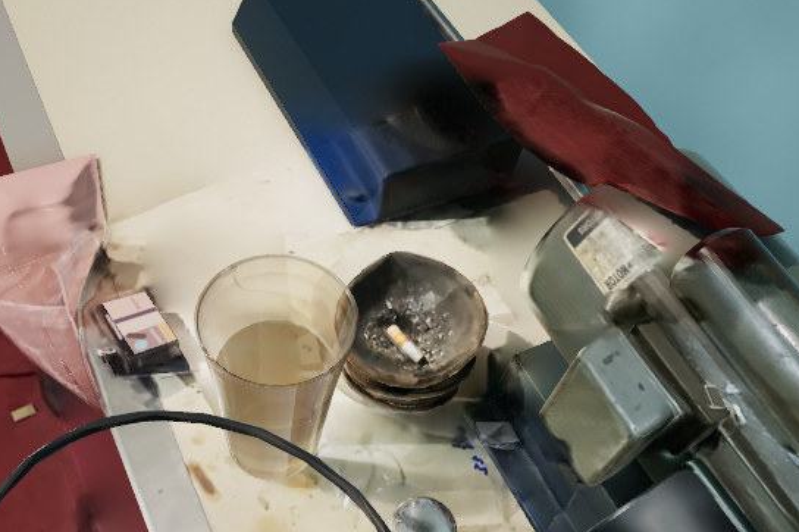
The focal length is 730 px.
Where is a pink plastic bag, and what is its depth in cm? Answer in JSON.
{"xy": [60, 231], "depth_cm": 55.4}
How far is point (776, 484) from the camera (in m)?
0.38
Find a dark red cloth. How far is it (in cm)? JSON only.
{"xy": [528, 55], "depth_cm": 54.8}
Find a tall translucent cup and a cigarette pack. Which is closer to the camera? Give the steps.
Tall translucent cup: at (275, 325), depth ~ 46.0 cm
Cigarette pack: at (131, 318), depth ~ 52.6 cm
Compare the depths: 46.0 < 52.6
Closer to the camera: tall translucent cup
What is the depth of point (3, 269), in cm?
52.5
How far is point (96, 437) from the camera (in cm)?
142.0
